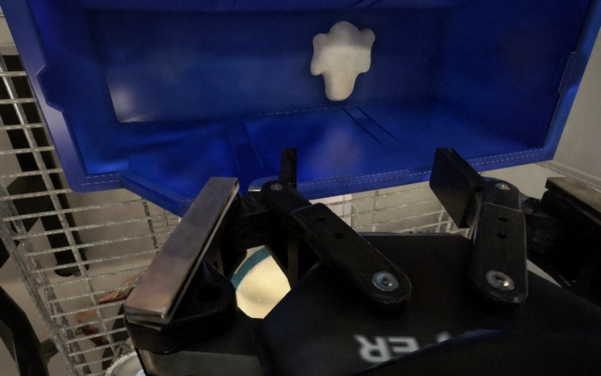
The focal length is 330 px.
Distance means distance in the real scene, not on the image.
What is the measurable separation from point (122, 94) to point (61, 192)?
0.353 feet

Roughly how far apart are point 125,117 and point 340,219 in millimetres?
255

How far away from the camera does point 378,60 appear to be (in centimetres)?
32.4

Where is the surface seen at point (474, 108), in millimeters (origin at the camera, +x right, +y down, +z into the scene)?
(165, -75, 311)

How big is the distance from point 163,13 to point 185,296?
25.5 centimetres

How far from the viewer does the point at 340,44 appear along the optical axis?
0.923ft

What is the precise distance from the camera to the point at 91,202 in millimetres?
1000

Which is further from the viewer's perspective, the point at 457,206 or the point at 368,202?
the point at 368,202

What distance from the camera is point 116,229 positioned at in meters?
1.062

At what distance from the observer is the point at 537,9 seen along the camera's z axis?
0.803ft

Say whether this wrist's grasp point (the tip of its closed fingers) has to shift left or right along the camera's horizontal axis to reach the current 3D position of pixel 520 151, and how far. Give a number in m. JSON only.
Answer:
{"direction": "right", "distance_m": 0.136}

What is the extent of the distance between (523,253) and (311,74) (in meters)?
0.264

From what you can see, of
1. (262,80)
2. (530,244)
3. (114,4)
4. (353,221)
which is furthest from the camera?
(353,221)

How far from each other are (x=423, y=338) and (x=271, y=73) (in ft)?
0.896

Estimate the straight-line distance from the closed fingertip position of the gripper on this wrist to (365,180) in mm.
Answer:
52

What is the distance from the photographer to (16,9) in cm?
17.4

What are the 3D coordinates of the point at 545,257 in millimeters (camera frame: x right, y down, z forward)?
(89, 25, 120)

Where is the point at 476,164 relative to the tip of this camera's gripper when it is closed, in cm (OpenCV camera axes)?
(9.9, -0.3, 7.3)

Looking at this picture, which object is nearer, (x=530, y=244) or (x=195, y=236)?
(x=195, y=236)

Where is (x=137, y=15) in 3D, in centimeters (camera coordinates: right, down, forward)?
(-12.5, -13.2, 25.2)

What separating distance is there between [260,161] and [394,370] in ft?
0.673

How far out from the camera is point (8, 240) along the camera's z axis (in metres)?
0.296

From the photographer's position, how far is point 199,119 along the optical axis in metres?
0.298

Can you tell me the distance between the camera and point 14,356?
3.05 inches

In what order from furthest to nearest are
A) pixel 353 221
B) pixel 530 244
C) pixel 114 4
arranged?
pixel 353 221 > pixel 114 4 > pixel 530 244

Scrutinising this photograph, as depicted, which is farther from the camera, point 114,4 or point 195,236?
point 114,4

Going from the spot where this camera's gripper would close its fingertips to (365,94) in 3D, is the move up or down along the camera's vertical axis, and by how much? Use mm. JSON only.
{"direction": "up", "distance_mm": 81}
